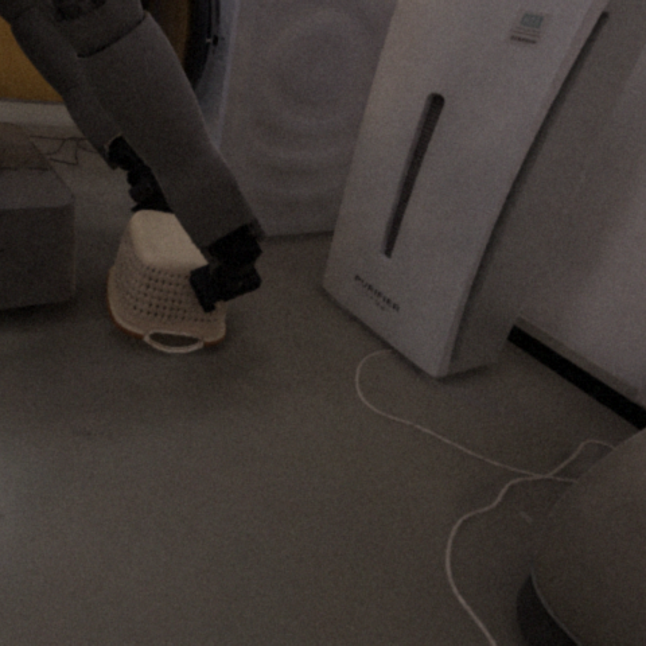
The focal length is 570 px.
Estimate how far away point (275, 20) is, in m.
1.25
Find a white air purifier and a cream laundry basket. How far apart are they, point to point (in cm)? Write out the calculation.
White air purifier: at (524, 106), depth: about 85.2 cm
Cream laundry basket: at (178, 256), depth: about 101.8 cm
Difference in the image plane: about 57.5 cm
Depth difference = 101.8 - 85.2 = 16.6 cm
Distance = sqrt(difference in the image plane^2 + depth difference^2) = sqrt(57.5^2 + 16.6^2) = 59.8 cm
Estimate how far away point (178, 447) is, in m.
0.86
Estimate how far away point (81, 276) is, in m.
1.24
